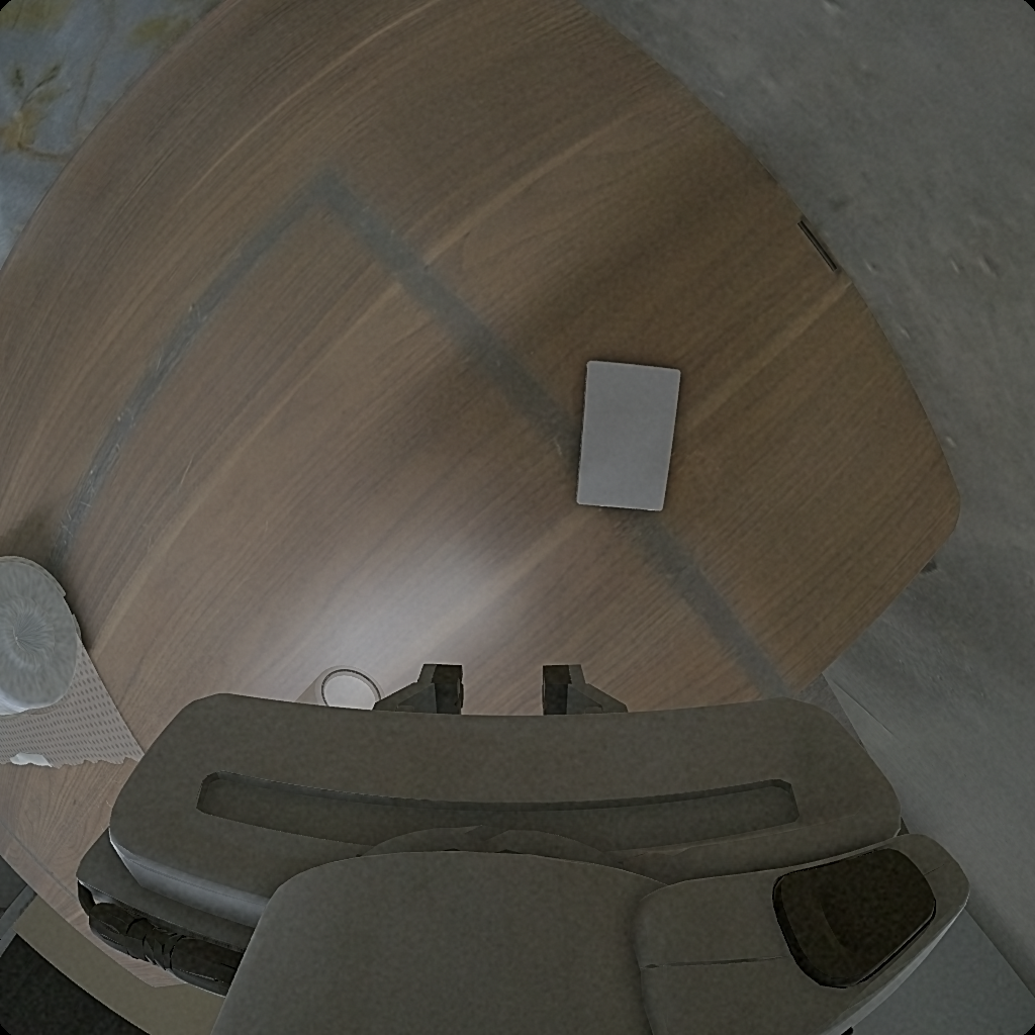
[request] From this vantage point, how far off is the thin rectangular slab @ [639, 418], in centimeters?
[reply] 27.2 cm.
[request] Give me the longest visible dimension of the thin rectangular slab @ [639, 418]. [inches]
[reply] 3.2 in.
